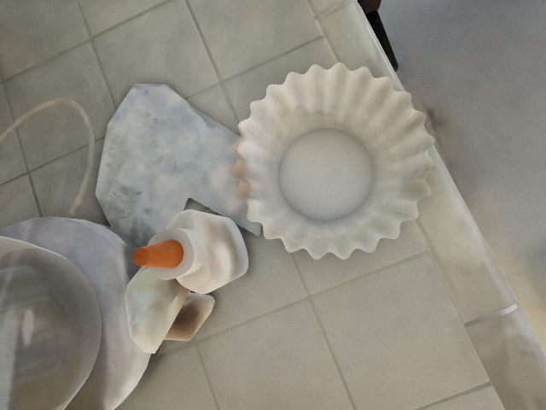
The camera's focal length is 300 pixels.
Estimate the distance from the camera to the spot at pixel column 130, row 289. Answer in centimetres. It's 19.4 centimeters away.
Does the gap between the lens and the white bottle at column 200, row 265 exceed 30 centimeters? Write 1 for yes and 0 for no. 0
I need to know which of the white bowl at column 320, row 169 and the spot at pixel column 541, row 129 is farther from the camera. Probably the spot at pixel column 541, row 129.
